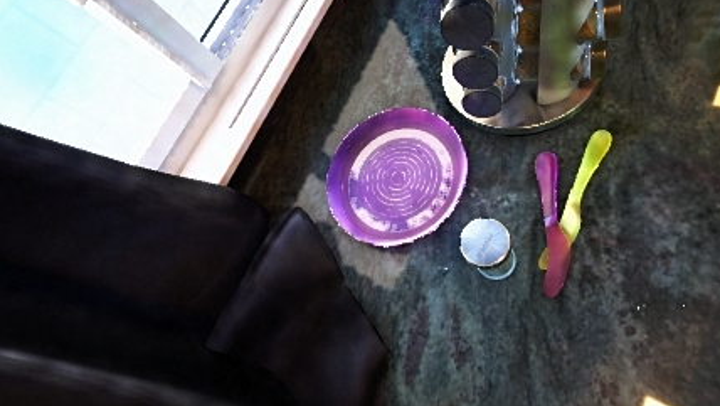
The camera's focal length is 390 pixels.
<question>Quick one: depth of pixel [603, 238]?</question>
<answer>375 millimetres</answer>
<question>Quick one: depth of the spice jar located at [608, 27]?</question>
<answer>308 millimetres</answer>
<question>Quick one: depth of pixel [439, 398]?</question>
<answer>400 millimetres</answer>
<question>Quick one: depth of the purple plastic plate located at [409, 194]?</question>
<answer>482 millimetres</answer>
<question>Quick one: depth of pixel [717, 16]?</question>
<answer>386 millimetres</answer>
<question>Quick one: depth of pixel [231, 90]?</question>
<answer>575 millimetres</answer>
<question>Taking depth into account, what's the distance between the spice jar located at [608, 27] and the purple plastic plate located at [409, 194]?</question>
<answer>272 millimetres</answer>
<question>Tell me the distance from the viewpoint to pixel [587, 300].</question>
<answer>365 millimetres</answer>
